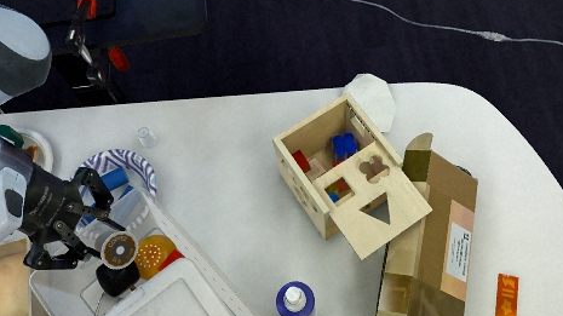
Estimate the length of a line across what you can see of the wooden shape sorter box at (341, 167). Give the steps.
True span ≈ 21.7 cm
Opposite edges: (307, 117), (391, 239)
Span in the image = √((391 − 307)² + (239 − 117)²) = 148 px
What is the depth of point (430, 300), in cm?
80.9
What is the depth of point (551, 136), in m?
1.85
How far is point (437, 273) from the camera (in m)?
0.83
